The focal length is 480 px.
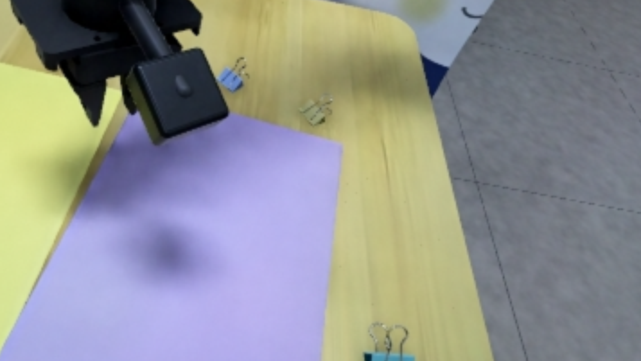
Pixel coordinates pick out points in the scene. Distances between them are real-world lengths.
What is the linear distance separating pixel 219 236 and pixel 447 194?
0.234 metres

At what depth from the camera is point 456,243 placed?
1.520 feet

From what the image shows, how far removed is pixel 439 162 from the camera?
20.56 inches

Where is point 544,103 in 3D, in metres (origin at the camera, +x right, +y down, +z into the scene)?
(0.847, -0.308, 2.030)

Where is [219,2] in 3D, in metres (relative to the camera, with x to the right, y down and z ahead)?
(-0.129, -0.226, 0.585)

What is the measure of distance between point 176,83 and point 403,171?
1.005 feet

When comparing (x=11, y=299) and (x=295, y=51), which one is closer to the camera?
(x=11, y=299)

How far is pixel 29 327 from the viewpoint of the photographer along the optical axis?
0.982 ft

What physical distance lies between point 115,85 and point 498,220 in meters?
1.345

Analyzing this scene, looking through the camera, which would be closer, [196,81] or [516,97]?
[196,81]

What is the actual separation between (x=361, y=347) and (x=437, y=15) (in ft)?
1.623

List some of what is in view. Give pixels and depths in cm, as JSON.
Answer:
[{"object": "purple paper sheet", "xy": [146, 331], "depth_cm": 32.5}]

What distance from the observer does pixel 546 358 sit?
1323 millimetres

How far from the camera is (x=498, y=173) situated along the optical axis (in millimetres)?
1697

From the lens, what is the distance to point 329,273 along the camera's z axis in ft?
1.318

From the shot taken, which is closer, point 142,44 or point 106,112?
point 142,44

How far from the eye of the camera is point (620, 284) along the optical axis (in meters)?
1.553

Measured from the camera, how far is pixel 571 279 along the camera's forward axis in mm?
1509
